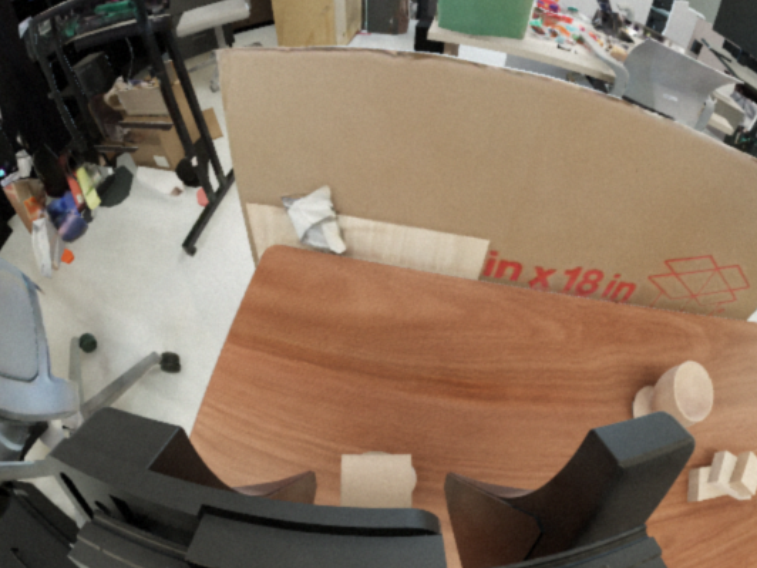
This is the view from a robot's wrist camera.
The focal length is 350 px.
Question: By how much should the gripper move forward to bring its tips level with the cardboard sheet at (x=528, y=174), in inches? No need to be exact. Number only.
Answer: 5

Question: How far left or right should I steer the arm to line up with the cardboard sheet at (x=528, y=174), in inches? No need to be exact.
Answer: right by 4

Question: The gripper tips — how far from the crumpled silvery wrapping at (x=310, y=224), in inches? No need to be exact. Number only.
Answer: 8

Question: Tell me whether the jaws would still fall short of point (x=537, y=486) once pushed 3 inches along their axis.
Answer: No

Question: Is the gripper lined up with point (x=396, y=406) to within 2 inches?
Answer: Yes

